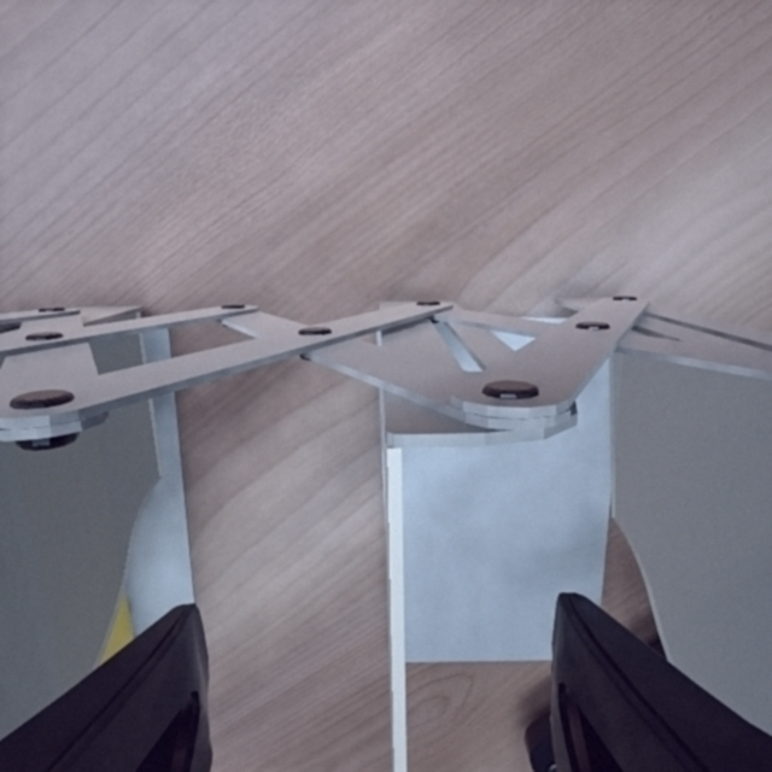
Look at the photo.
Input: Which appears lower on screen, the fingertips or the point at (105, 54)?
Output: The fingertips.
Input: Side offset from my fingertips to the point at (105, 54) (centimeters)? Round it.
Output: Left 8 cm.
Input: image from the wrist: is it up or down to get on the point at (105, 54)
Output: Up.
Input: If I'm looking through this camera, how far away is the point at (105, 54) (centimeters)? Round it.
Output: 20 cm.
